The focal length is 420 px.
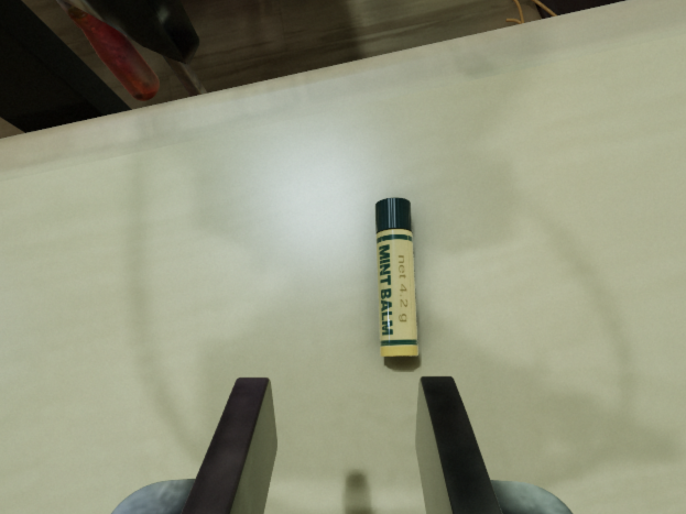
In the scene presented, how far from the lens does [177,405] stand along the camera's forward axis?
0.606 feet

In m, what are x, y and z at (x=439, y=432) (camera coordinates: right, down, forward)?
(0.018, 0.032, 0.071)

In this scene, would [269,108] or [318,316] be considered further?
[269,108]

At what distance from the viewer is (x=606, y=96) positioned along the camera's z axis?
0.201m

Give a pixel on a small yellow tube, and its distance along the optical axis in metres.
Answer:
(399, 252), 0.176 metres

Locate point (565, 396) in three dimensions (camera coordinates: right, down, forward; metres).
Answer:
(0.095, 0.061, 0.169)

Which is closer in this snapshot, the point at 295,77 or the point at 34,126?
the point at 295,77

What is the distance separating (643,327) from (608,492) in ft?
0.232

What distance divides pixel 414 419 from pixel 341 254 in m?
0.080

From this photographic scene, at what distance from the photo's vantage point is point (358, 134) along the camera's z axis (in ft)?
0.684

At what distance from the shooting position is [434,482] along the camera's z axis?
7.1cm

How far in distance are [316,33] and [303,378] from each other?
44.96 inches

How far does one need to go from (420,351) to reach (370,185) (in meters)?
0.081

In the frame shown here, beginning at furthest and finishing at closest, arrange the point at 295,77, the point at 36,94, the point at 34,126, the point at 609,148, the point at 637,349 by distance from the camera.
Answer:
the point at 34,126 → the point at 36,94 → the point at 295,77 → the point at 609,148 → the point at 637,349

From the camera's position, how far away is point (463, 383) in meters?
0.175

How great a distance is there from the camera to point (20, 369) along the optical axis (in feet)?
0.644

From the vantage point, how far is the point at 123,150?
0.719 feet

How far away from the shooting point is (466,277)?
0.610ft
